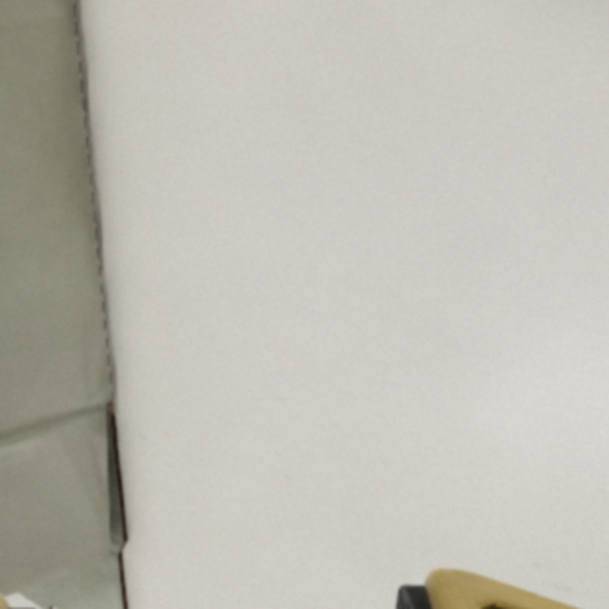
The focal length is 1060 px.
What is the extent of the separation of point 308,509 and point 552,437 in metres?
0.06

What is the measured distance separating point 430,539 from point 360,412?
0.091 feet

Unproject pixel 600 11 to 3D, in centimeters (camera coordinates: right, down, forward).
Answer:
(3.9, -3.8, 13.9)

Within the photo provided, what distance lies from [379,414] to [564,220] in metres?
0.06

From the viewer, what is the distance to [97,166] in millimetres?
213

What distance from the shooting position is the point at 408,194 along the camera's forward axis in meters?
0.17

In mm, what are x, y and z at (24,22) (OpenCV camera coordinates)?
(-51, -51, 193)

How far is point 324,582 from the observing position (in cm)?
22.1

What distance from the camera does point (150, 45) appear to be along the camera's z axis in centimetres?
19.1

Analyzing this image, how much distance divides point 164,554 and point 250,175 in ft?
0.36

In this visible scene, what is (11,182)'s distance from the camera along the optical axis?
205 millimetres

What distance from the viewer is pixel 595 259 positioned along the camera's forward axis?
0.15 metres

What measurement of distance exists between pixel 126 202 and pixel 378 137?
0.06m

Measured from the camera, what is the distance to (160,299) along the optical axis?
21.7 cm

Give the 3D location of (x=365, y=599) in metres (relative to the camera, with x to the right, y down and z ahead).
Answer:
(0.013, 0.061, 0.215)

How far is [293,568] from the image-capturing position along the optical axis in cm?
22.6

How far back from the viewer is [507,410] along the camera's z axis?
0.17 m
